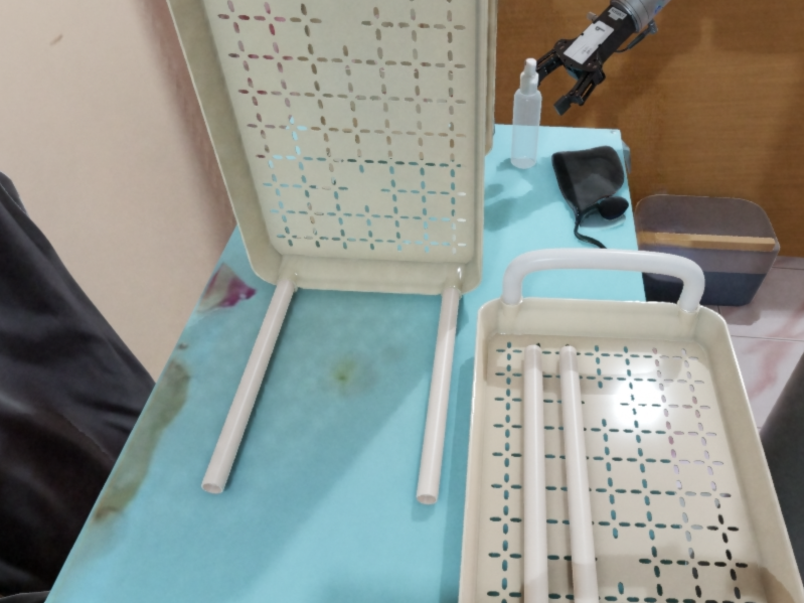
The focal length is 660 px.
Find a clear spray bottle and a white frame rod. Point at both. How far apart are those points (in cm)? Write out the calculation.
Clear spray bottle: pixel (520, 129), depth ~ 90.4 cm
White frame rod: pixel (534, 372), depth ~ 65.7 cm
Gap across the image ~ 33.4 cm
Depth gap = 90.4 - 65.7 = 24.7 cm
Straight-line distance = sqrt(gap across the image**2 + depth gap**2) = sqrt(33.4**2 + 24.7**2) = 41.5 cm
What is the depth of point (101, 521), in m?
0.56
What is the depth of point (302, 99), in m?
0.63
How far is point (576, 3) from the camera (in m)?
1.53
